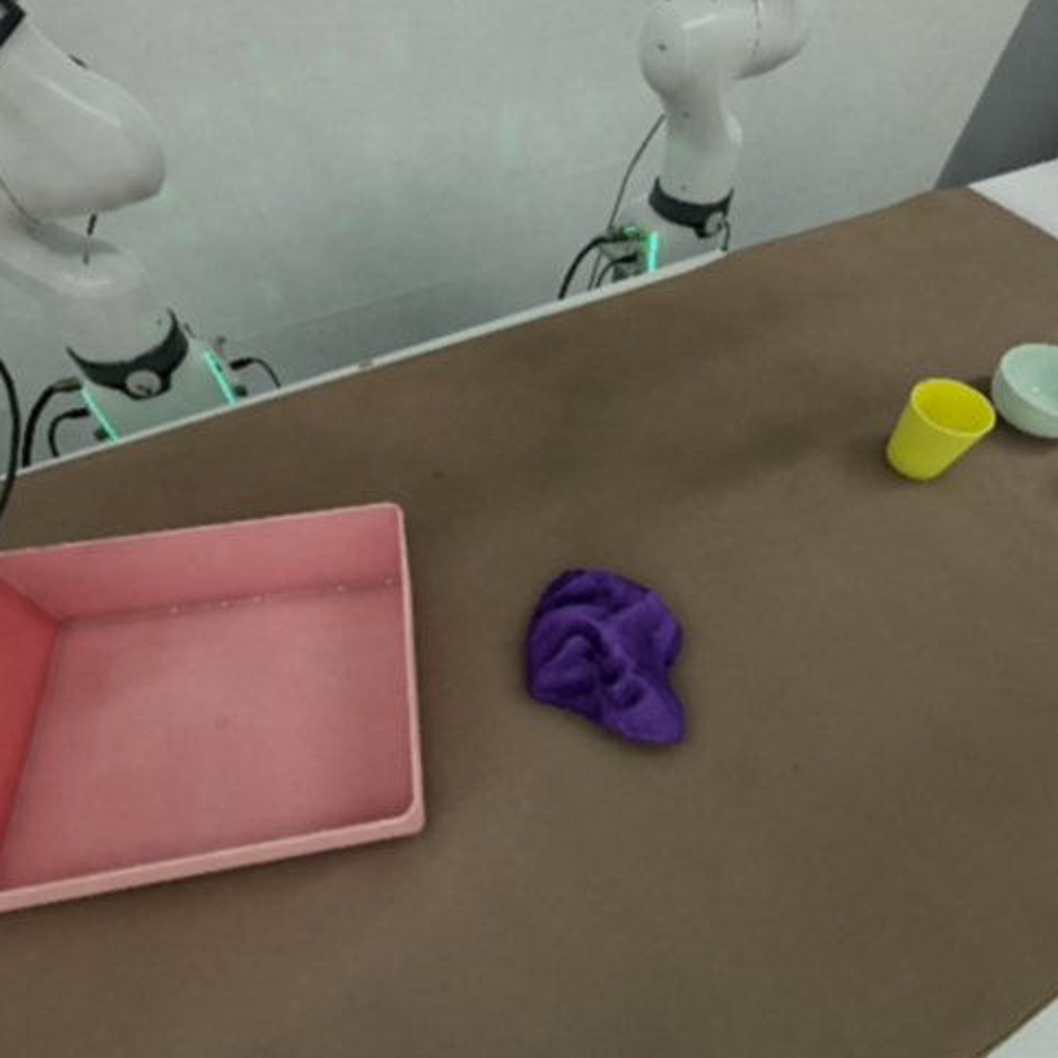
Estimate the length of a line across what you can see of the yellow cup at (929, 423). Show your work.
Physical size ≈ 6.9 cm
Endpoints: (909, 403), (959, 453)
Size in the image = √((959 - 909)² + (453 - 403)²) = 71 px
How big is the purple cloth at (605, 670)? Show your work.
Physical size ≈ 12.4 cm
Endpoints: (605, 571), (605, 727)
Size in the image = 727 - 571 = 156 px
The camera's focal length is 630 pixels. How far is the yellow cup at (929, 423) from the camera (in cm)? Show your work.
Depth = focal length × physical size / size in the image = 630 × 6.9 / 71 = 61.2 cm
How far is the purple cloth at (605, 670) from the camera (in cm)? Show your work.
Depth = focal length × physical size / size in the image = 630 × 12.4 / 156 = 50.1 cm
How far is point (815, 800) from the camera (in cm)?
48.3
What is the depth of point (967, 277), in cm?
87.9
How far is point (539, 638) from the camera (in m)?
0.52
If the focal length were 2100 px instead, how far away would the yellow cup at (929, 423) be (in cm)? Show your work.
Depth = focal length × physical size / size in the image = 2100 × 6.9 / 71 = 204.1 cm
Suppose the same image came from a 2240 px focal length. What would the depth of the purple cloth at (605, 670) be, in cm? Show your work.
Depth = focal length × physical size / size in the image = 2240 × 12.4 / 156 = 178.1 cm
